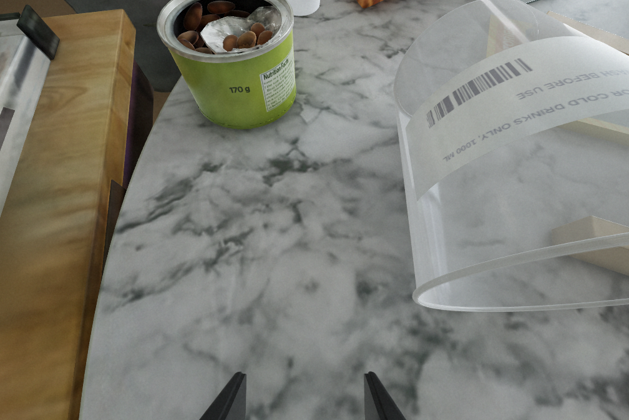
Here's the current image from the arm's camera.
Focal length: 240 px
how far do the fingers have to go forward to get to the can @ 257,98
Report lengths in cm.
9.1 cm.
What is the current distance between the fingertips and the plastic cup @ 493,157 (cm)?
8.9 cm.
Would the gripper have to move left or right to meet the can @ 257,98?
Left.
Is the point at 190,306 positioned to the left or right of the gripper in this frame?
Left.
